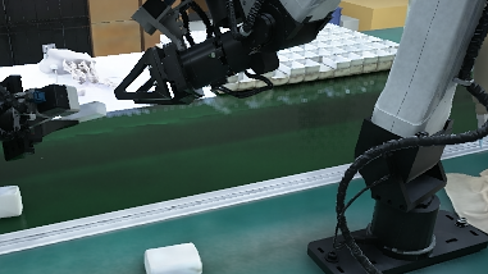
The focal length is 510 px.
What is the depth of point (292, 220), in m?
0.637
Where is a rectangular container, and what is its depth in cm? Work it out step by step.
Pixel: (159, 261)
Edge pixels: (144, 267), (199, 257)
Size in the image = √((199 - 144)² + (267 - 257)²) = 56 px
Physical size ≈ 6.0 cm
Distance from the camera = focal length × physical size / size in the image = 510 × 6.0 / 56 = 54.6 cm
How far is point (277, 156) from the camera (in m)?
0.808
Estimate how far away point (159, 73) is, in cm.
63.6
